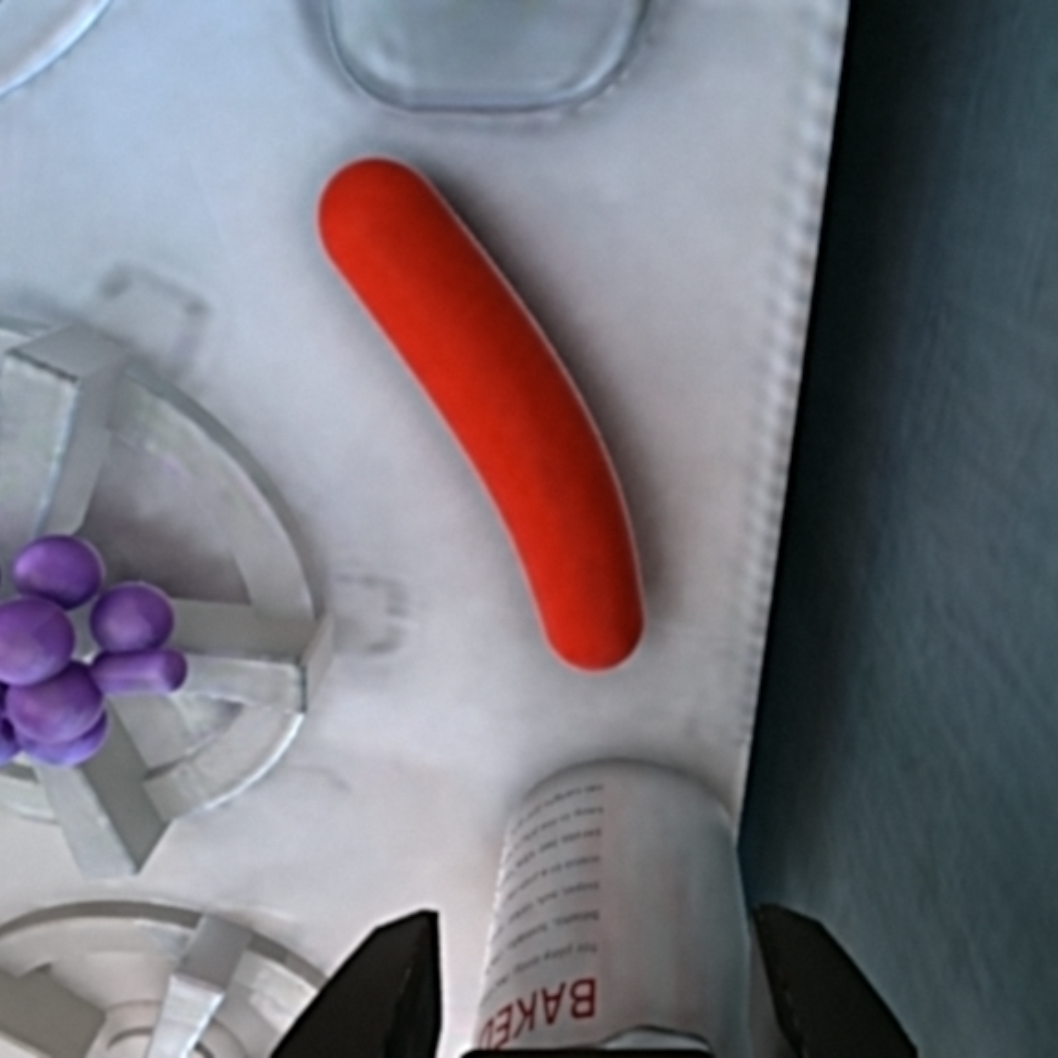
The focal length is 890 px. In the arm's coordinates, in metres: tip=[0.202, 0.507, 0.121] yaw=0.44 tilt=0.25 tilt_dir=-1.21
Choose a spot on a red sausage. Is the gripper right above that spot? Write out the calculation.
Red sausage: at (588, 627)
Where the gripper would land: (604, 717)
Error right in the picture ≈ -0.003 m
Error up in the picture ≈ 0.041 m
Picture right, in the arm's axes = (cos(yaw), sin(yaw)) = (cos(0.44), sin(0.44)) = (0.905, 0.426)
Picture up, in the arm's axes = (-sin(yaw), cos(yaw)) = (-0.426, 0.905)
Move = error right × picture right + error up × picture up = -0.003 × (0.905, 0.426) + 0.041 × (-0.426, 0.905) = (-0.020, 0.036) m
Goal = tip + move = (0.202, 0.507) + (-0.020, 0.036) = (0.182, 0.543) m
Length of the move = √((-0.020)² + 0.036²) = 0.041 m
Lined up (within 0.02 m)? 0.041 ≥ 0.02, so no
